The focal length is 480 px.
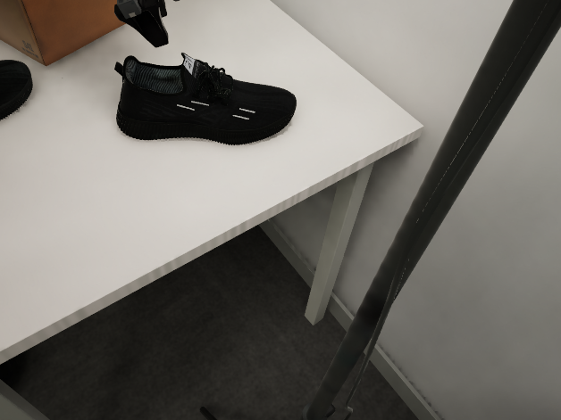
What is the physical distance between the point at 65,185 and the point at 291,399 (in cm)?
83.8

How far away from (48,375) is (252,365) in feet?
1.692

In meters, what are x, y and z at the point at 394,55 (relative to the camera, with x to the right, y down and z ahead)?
(0.182, -0.247, 0.764)

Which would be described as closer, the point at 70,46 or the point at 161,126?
the point at 161,126

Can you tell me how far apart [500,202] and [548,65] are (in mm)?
221

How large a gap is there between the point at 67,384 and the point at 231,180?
0.860m

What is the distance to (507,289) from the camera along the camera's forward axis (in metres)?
0.785

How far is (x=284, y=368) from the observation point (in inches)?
49.87

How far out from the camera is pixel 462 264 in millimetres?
850

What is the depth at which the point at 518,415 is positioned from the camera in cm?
90.7

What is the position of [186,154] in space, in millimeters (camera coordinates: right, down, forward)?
(-136, -80, 690)

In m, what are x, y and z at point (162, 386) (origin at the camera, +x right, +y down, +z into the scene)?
(-0.301, 0.450, 1.218)

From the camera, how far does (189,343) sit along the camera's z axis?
50.79 inches

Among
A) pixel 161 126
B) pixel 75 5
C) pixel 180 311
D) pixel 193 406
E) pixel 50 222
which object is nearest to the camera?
pixel 50 222

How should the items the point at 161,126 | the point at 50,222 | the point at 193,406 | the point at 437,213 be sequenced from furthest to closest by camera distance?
the point at 193,406, the point at 161,126, the point at 50,222, the point at 437,213

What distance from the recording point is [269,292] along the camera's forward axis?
1400 mm

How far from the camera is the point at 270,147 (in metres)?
0.711

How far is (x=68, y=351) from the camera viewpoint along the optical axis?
125.5cm

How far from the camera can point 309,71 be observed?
0.828 metres

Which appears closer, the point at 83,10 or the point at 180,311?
the point at 83,10

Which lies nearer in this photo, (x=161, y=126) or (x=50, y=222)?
(x=50, y=222)

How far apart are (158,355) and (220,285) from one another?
0.257 metres

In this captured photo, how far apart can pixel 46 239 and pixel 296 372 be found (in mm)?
847
